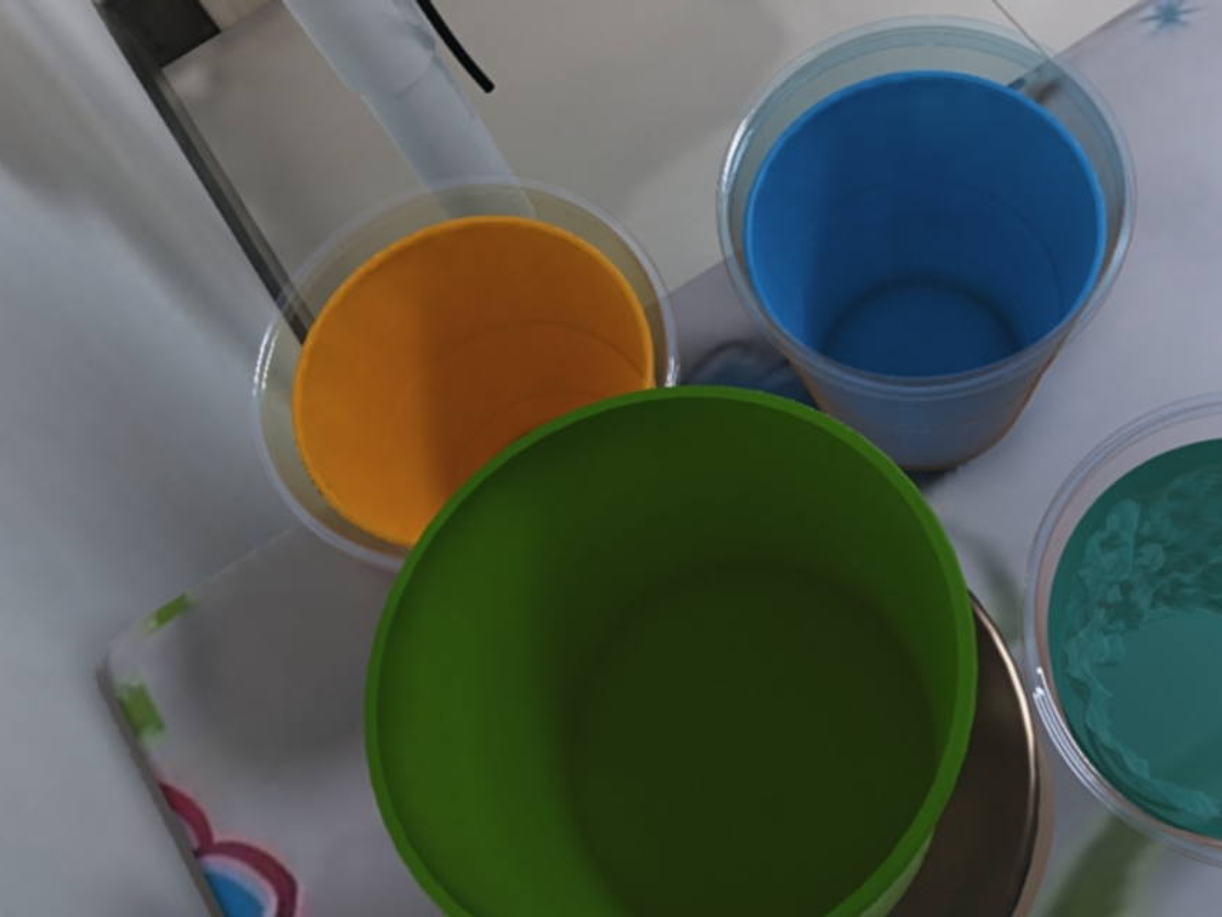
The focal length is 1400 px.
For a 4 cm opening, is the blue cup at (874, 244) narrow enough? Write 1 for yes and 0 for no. 0
